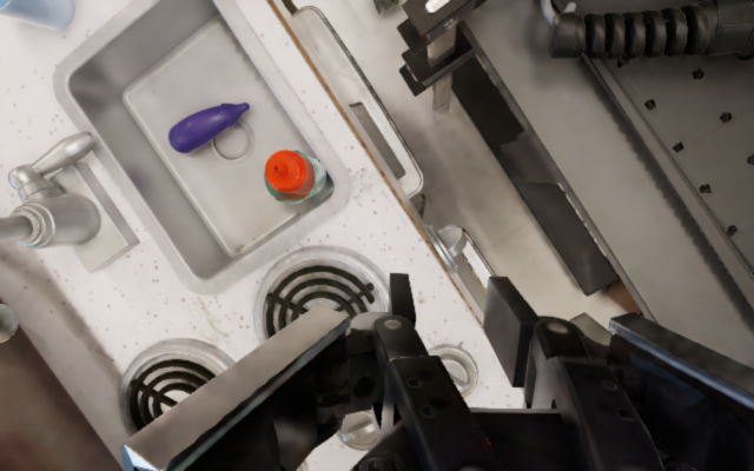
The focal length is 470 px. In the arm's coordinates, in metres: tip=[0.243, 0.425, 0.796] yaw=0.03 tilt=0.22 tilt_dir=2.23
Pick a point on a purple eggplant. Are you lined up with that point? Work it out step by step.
Purple eggplant: at (197, 128)
Where the gripper would land: (434, 192)
Offset right in the image ~ -0.238 m
Offset up in the image ~ 0.075 m
Image right, in the arm's axes = (cos(yaw), sin(yaw)) = (cos(0.03), sin(0.03)) = (1.000, 0.030)
Image up, in the arm's axes = (-sin(yaw), cos(yaw)) = (-0.030, 1.000)
Move = offset right * image right + offset up * image up = -0.238 * (1.000, 0.030) + 0.075 * (-0.030, 1.000) = (-0.240, 0.068) m
Target = tip + move = (0.243, 0.425) + (-0.240, 0.068) = (0.003, 0.493) m
Distance to move = sqrt((-0.240)**2 + 0.068**2) = 0.249 m
Lined up (within 0.02 m)? 0.249 >= 0.02, so no
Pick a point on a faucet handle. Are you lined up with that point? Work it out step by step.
Faucet handle: at (59, 154)
Where the gripper would land: (434, 192)
Offset right in the image ~ -0.322 m
Offset up in the image ~ 0.045 m
Image right, in the arm's axes = (cos(yaw), sin(yaw)) = (cos(0.03), sin(0.03)) = (1.000, 0.030)
Image up, in the arm's axes = (-sin(yaw), cos(yaw)) = (-0.030, 1.000)
Move = offset right * image right + offset up * image up = -0.322 * (1.000, 0.030) + 0.045 * (-0.030, 1.000) = (-0.323, 0.035) m
Target = tip + move = (0.243, 0.425) + (-0.323, 0.035) = (-0.080, 0.460) m
Distance to move = sqrt((-0.323)**2 + 0.035**2) = 0.325 m
Lined up (within 0.02 m)? 0.325 >= 0.02, so no
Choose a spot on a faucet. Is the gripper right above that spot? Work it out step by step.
Faucet: at (7, 233)
Where the gripper would land: (434, 192)
Offset right in the image ~ -0.314 m
Offset up in the image ~ -0.015 m
Image right, in the arm's axes = (cos(yaw), sin(yaw)) = (cos(0.03), sin(0.03)) = (1.000, 0.030)
Image up, in the arm's axes = (-sin(yaw), cos(yaw)) = (-0.030, 1.000)
Move = offset right * image right + offset up * image up = -0.314 * (1.000, 0.030) + (-0.015) * (-0.030, 1.000) = (-0.314, -0.024) m
Target = tip + move = (0.243, 0.425) + (-0.314, -0.024) = (-0.071, 0.401) m
Distance to move = sqrt((-0.314)**2 + (-0.024)**2) = 0.315 m
Lined up (within 0.02 m)? 0.315 >= 0.02, so no
